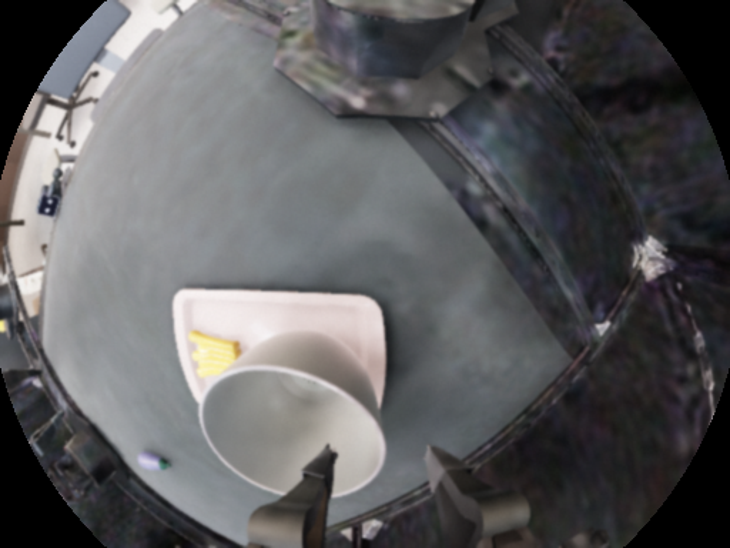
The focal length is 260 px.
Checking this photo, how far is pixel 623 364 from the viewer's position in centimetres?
18.7

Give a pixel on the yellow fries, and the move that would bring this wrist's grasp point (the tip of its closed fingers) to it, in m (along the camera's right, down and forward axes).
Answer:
(211, 350), offset (-0.165, -0.030, 0.097)

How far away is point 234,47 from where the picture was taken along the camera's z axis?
0.616 feet

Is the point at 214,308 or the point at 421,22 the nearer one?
the point at 421,22

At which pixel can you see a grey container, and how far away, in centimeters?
[318, 373], 12.7 centimeters

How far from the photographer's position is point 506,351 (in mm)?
240

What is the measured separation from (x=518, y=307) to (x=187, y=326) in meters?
0.342

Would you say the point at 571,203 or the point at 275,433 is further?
the point at 571,203

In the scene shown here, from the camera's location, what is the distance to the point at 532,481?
0.184m

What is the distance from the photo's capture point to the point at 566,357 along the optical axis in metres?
0.239

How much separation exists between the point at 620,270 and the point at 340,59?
411 millimetres

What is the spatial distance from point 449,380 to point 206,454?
0.361 m

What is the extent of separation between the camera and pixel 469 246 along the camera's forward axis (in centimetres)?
22.1

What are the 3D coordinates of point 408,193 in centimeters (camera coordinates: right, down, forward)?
(3.8, -7.0, 21.6)

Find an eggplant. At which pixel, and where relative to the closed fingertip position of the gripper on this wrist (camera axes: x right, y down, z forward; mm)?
(148, 464), offset (-383, 221, 120)

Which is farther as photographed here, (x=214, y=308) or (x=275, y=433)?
(x=214, y=308)

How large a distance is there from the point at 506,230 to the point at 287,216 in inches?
8.10

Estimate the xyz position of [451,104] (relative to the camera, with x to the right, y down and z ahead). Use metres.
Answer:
(0.073, -0.143, 0.179)

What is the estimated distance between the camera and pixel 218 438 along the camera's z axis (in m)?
0.140

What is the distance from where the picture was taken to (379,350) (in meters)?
0.225
